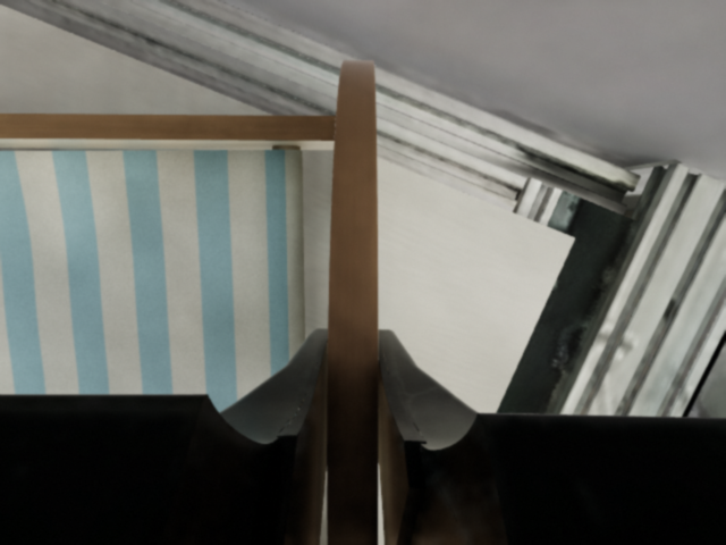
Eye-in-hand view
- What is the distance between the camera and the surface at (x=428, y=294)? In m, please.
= 0.371
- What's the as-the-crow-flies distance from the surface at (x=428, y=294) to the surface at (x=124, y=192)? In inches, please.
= 8.5
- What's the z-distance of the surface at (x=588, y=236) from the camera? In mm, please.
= 377
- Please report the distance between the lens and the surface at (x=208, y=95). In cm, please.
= 35.2
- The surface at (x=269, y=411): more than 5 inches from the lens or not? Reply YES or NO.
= NO
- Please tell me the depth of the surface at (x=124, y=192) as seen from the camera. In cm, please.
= 26.9
